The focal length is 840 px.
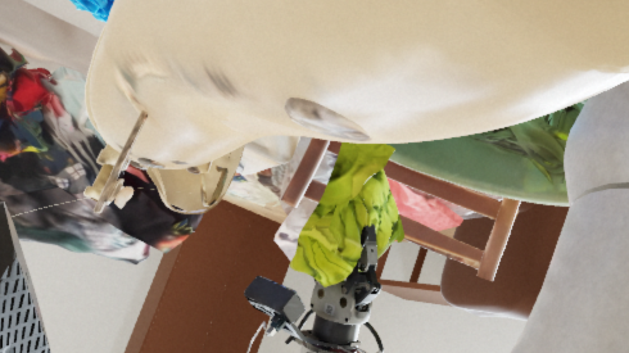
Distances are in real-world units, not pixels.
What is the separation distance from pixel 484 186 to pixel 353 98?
119.2 centimetres

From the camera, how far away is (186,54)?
0.34 m

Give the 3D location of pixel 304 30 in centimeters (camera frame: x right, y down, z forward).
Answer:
(-0.2, -4.0, 23.0)

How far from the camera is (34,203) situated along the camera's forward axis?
1465 millimetres

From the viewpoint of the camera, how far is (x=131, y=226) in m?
1.35

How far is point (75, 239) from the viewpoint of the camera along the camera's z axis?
4.985ft

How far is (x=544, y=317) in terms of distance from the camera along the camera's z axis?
23.48 inches

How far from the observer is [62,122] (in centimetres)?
127.5

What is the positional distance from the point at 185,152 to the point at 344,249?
0.52 m

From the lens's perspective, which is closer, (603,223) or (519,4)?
(519,4)

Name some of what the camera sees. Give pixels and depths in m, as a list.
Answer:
- wooden chair (442, 190): 1.443 m

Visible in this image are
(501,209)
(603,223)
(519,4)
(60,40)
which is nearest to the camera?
(519,4)

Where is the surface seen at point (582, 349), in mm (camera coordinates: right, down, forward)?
(178, 115, 545)

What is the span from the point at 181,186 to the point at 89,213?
0.99 metres

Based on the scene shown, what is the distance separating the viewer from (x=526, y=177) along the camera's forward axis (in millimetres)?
1371

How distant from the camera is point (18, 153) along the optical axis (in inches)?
49.73

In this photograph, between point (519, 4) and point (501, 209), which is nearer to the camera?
point (519, 4)

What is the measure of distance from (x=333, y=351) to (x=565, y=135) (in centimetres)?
51.2
